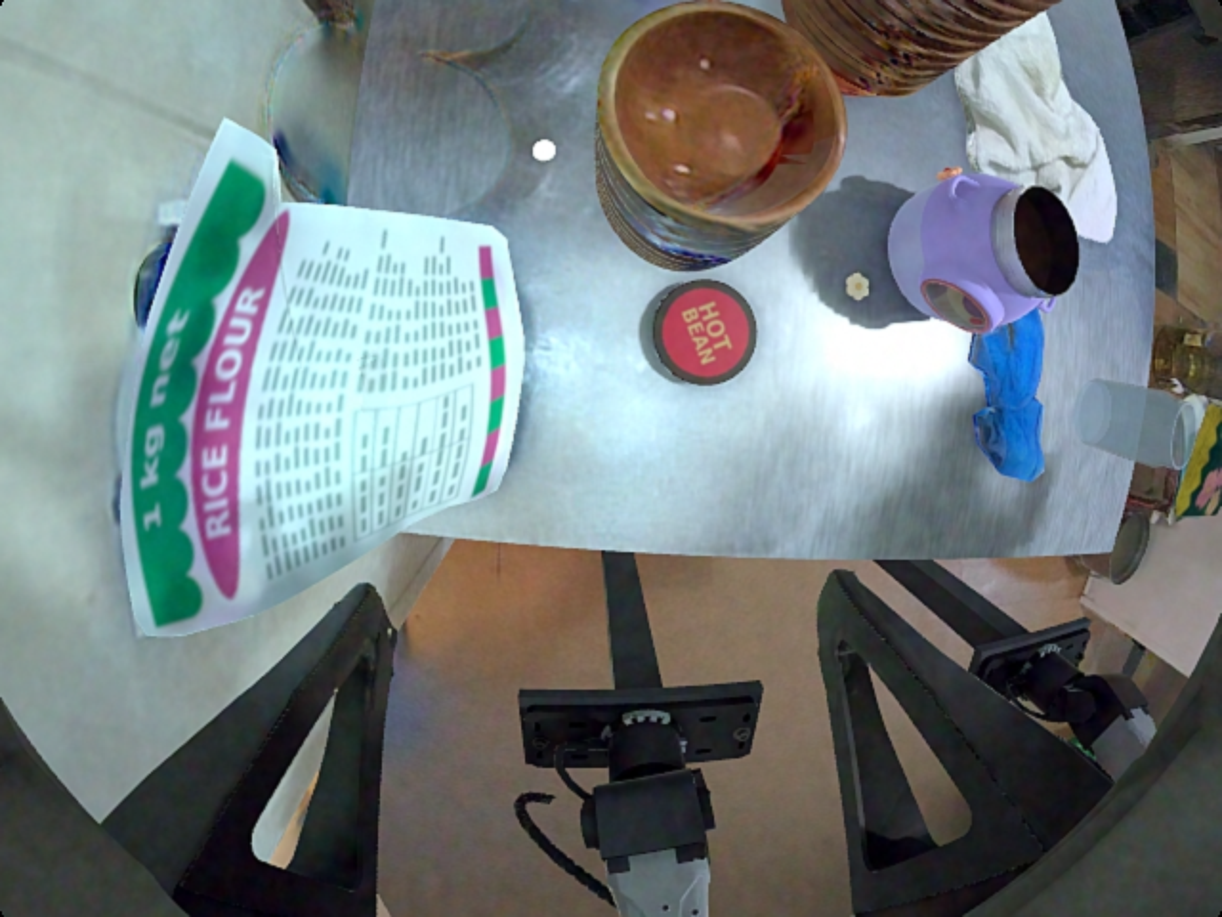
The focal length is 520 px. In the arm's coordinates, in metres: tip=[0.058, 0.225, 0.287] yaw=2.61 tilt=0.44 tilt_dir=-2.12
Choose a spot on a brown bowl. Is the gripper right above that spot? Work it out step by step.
Brown bowl: pixel (697, 106)
Going straight down, the gripper lands at: (592, 411)
Gap right in the picture ≈ 0.052 m
Gap up in the picture ≈ 0.166 m
Picture right, in the arm's axes = (cos(yaw), sin(yaw)) = (cos(2.61), sin(2.61)) = (-0.862, 0.507)
Picture up, in the arm's axes = (-sin(yaw), cos(yaw)) = (-0.507, -0.862)
Move = gap right × picture right + gap up × picture up = 0.052 × (-0.862, 0.507) + 0.166 × (-0.507, -0.862) = (-0.129, -0.117) m
New position = tip + move = (0.058, 0.225) + (-0.129, -0.117) = (-0.071, 0.108) m
Length of the move = √((-0.129)² + (-0.117)²) = 0.174 m
Lined up (within 0.02 m)? 0.174 ≥ 0.02, so no
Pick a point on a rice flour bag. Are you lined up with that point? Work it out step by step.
Rice flour bag: pixel (344, 428)
Going straight down, the gripper lands at: (592, 411)
Gap right in the picture ≈ -0.110 m
Gap up in the picture ≈ 0.018 m (measured in the arm's xy plane; from this camera angle, the point appears below the landing spot)
Picture right, in the arm's axes = (cos(yaw), sin(yaw)) = (cos(2.61), sin(2.61)) = (-0.862, 0.507)
Picture up, in the arm's axes = (-sin(yaw), cos(yaw)) = (-0.507, -0.862)
Move = gap right × picture right + gap up × picture up = -0.110 × (-0.862, 0.507) + 0.018 × (-0.507, -0.862) = (0.086, -0.071) m
New position = tip + move = (0.058, 0.225) + (0.086, -0.071) = (0.144, 0.154) m
Length of the move = √(0.086² + (-0.071)²) = 0.112 m
Lined up (within 0.02 m)? 0.112 ≥ 0.02, so no
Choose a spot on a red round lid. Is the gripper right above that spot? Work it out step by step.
Red round lid: pixel (692, 321)
Going straight down, the gripper lands at: (592, 411)
Gap right in the picture ≈ 0.066 m
Gap up in the picture ≈ 0.061 m
Picture right, in the arm's axes = (cos(yaw), sin(yaw)) = (cos(2.61), sin(2.61)) = (-0.862, 0.507)
Picture up, in the arm's axes = (-sin(yaw), cos(yaw)) = (-0.507, -0.862)
Move = gap right × picture right + gap up × picture up = 0.066 × (-0.862, 0.507) + 0.061 × (-0.507, -0.862) = (-0.088, -0.019) m
New position = tip + move = (0.058, 0.225) + (-0.088, -0.019) = (-0.030, 0.206) m
Length of the move = √((-0.088)² + (-0.019)²) = 0.090 m
Lined up (within 0.02 m)? 0.090 ≥ 0.02, so no
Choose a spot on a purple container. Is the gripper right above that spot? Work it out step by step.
Purple container: pixel (957, 266)
Going straight down, the gripper lands at: (592, 411)
Gap right in the picture ≈ 0.221 m
Gap up in the picture ≈ 0.102 m
Picture right, in the arm's axes = (cos(yaw), sin(yaw)) = (cos(2.61), sin(2.61)) = (-0.862, 0.507)
Picture up, in the arm's axes = (-sin(yaw), cos(yaw)) = (-0.507, -0.862)
Move = gap right × picture right + gap up × picture up = 0.221 × (-0.862, 0.507) + 0.102 × (-0.507, -0.862) = (-0.242, 0.024) m
New position = tip + move = (0.058, 0.225) + (-0.242, 0.024) = (-0.184, 0.249) m
Length of the move = √((-0.242)² + 0.024²) = 0.243 m
Lined up (within 0.02 m)? 0.243 ≥ 0.02, so no
